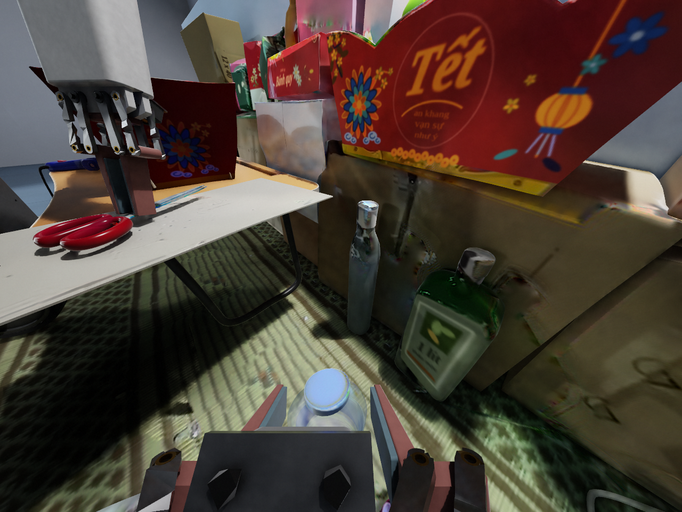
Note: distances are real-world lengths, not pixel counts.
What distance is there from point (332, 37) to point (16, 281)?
445 millimetres

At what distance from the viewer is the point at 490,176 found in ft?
0.702

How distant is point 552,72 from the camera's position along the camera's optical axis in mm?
163

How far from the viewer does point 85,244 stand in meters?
0.184

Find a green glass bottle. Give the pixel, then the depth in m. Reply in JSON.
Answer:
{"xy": [443, 355], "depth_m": 0.285}

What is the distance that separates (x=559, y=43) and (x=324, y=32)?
436mm

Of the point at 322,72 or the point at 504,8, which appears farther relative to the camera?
the point at 322,72

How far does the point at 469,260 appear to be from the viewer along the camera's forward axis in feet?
0.747

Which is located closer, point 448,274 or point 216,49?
point 448,274

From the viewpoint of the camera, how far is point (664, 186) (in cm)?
23.4

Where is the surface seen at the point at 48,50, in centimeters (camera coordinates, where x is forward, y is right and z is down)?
(18.2, -26.4, -18.5)

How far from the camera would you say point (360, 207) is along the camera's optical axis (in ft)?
0.907

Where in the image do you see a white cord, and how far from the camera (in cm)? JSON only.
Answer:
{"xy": [615, 496], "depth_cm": 23.9}

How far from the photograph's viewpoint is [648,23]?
131mm

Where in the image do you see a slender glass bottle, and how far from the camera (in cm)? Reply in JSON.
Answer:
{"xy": [359, 269], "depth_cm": 32.9}

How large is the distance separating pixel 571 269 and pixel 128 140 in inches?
18.98

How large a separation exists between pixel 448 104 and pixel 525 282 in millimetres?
229

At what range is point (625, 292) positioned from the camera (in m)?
0.208

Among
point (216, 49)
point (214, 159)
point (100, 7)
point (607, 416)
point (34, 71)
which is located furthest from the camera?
point (216, 49)

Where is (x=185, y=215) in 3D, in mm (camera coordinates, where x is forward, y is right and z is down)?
(270, -209, -54)
